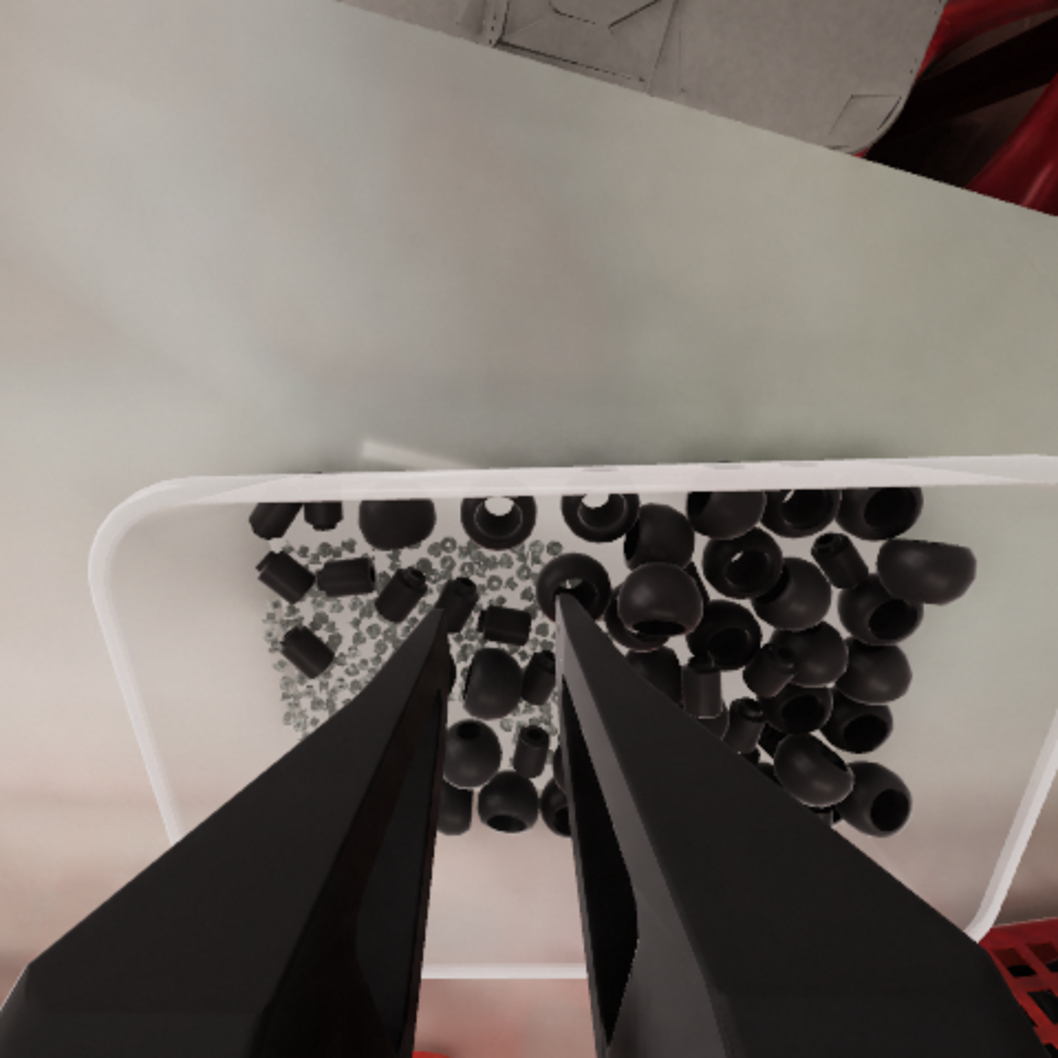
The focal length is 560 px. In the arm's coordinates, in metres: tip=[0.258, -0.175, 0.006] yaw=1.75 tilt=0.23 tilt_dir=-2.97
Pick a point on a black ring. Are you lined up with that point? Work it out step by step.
Black ring: at (486, 527)
Going straight down, the gripper lands at: (502, 562)
Gap right in the image ~ -0.004 m
Gap up in the image ~ 0.011 m
Image right, in the arm's axes = (cos(yaw), sin(yaw)) = (cos(1.75), sin(1.75)) = (-0.178, 0.984)
Image up, in the arm's axes = (-sin(yaw), cos(yaw)) = (-0.984, -0.178)
Move = gap right * image right + gap up * image up = -0.004 * (-0.178, 0.984) + 0.011 * (-0.984, -0.178) = (-0.010, -0.006) m
Goal = tip + move = (0.258, -0.175) + (-0.010, -0.006) = (0.248, -0.181) m
Length of the move = sqrt((-0.010)**2 + (-0.006)**2) = 0.012 m
Lined up (within 0.02 m)? 0.012 < 0.02, so yes
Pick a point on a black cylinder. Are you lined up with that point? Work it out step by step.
Black cylinder: at (461, 596)
Going straight down, the gripper lands at: (502, 562)
Gap right in the image ~ -0.010 m
Gap up in the image ~ -0.004 m
Image right, in the arm's axes = (cos(yaw), sin(yaw)) = (cos(1.75), sin(1.75)) = (-0.178, 0.984)
Image up, in the arm's axes = (-sin(yaw), cos(yaw)) = (-0.984, -0.178)
Move = gap right * image right + gap up * image up = -0.010 * (-0.178, 0.984) + (-0.004) * (-0.984, -0.178) = (0.006, -0.009) m
Goal = tip + move = (0.258, -0.175) + (0.006, -0.009) = (0.264, -0.184) m
Length of the move = sqrt(0.006**2 + (-0.009)**2) = 0.011 m
Lined up (within 0.02 m)? 0.011 < 0.02, so yes
